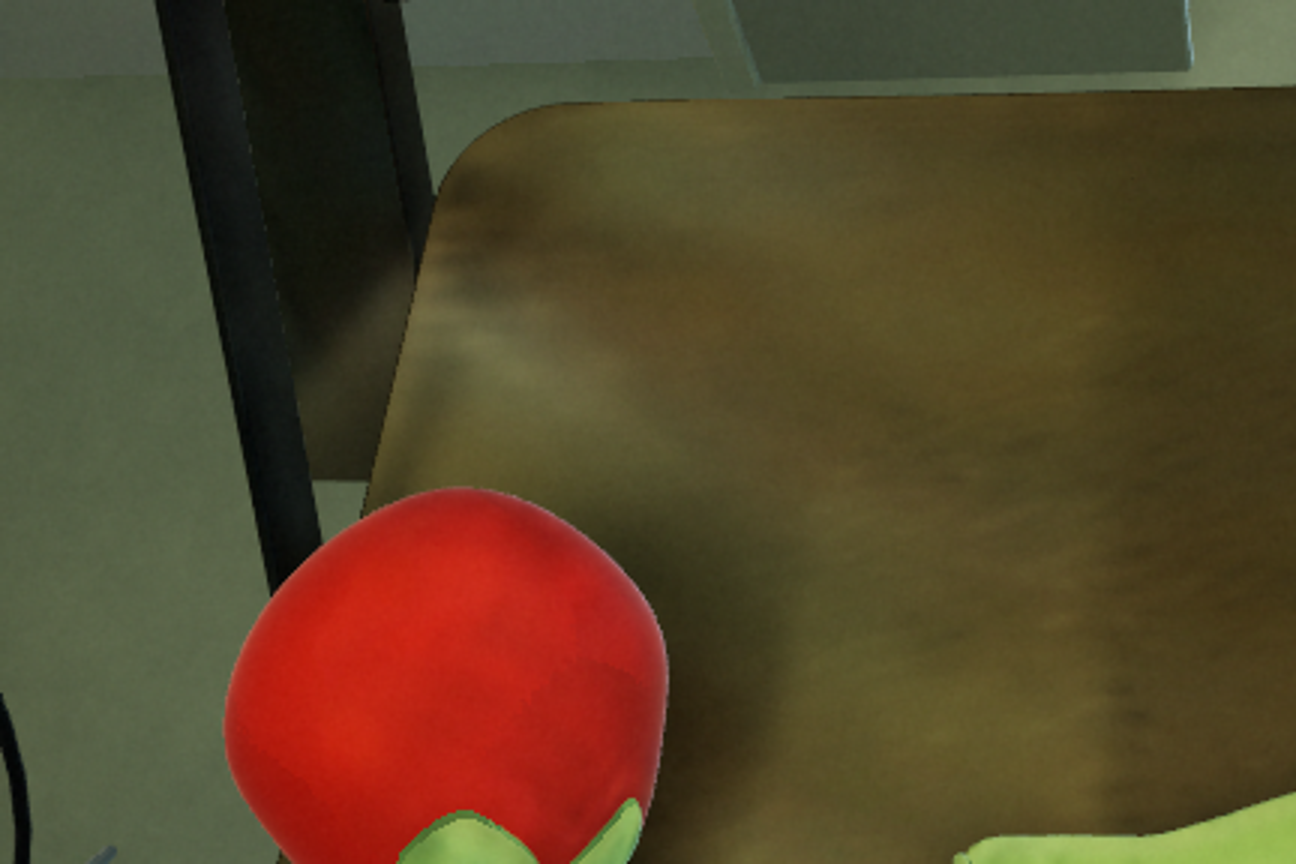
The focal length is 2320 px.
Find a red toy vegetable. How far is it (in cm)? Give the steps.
Location: (490, 721)
Endpoints: (231, 675), (669, 675)
Apparent span = 669 - 231 = 438 px
Real span ≈ 5.1 cm
Depth = focal length · real span / apparent span = 2320 · 5.1 / 438 = 27.0 cm
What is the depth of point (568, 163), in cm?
35.3
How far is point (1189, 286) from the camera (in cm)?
31.8
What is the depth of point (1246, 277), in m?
0.317
